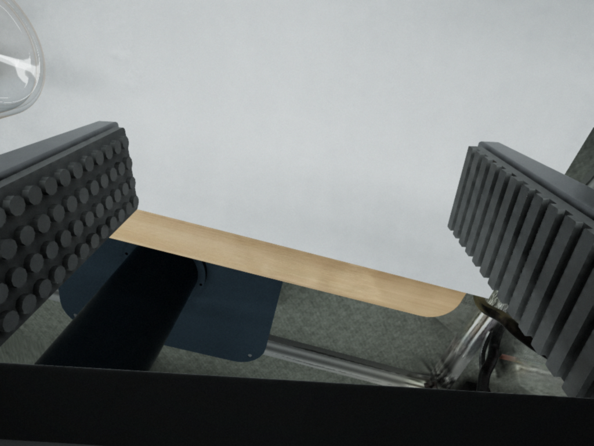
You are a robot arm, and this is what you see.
What's the lateral misalignment of the surface at (507, 29) relative to the jaws? Reply in plain English.
Best guess: 10.5 cm to the right.

relative position of the surface at (567, 0) wrt fingertips in gripper coords
Reply in plain English.
13.0 cm to the right, 4.7 cm up and 11.5 cm forward to get there.

What 3D move, in the hand's own frame, puts the fingertips on the surface at (263, 173)? Reply in plain English.
Looks like 2.7 cm to the left, 5.0 cm down and 12.8 cm forward.

how far do the fingers have to go forward to get to the surface at (507, 29)
Reply in plain English.
About 11.7 cm along the axis.

Up or down in my own frame, to aim at the surface at (507, 29)? Reply in plain English.
Up, in the camera frame.

